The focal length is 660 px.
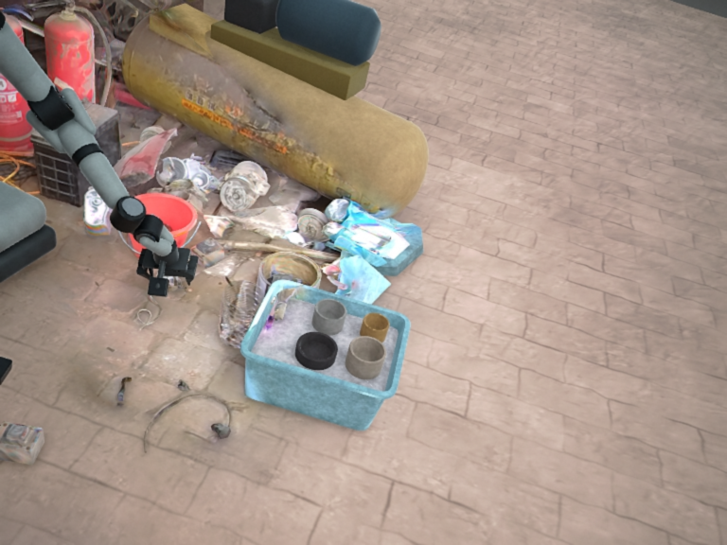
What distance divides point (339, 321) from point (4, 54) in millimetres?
862

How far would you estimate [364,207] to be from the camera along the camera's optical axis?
1855 millimetres

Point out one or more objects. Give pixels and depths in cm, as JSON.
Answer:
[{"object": "yellow gas tank", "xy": [268, 114], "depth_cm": 184.0}, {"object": "grey cup", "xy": [323, 316], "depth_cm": 143.3}]

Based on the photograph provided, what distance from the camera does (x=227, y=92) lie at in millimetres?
1862

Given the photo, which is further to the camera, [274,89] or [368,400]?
[274,89]

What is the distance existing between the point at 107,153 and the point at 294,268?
0.66m

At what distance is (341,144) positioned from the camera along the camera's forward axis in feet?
5.91

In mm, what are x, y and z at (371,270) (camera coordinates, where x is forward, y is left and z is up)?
(1748, -21, 6)

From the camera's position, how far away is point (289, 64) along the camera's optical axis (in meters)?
1.86

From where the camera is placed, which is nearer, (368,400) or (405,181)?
(368,400)

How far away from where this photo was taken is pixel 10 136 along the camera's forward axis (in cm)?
187.6

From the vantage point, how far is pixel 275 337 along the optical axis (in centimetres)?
142.0

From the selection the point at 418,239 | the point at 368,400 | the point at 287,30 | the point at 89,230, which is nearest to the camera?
the point at 368,400

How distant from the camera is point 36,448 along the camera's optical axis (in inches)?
47.82

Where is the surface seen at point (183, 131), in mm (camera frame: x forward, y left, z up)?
(2098, 573, 450)

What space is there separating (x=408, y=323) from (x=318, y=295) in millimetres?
217

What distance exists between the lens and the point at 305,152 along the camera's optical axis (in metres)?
1.83

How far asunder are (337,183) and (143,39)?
70.9 cm
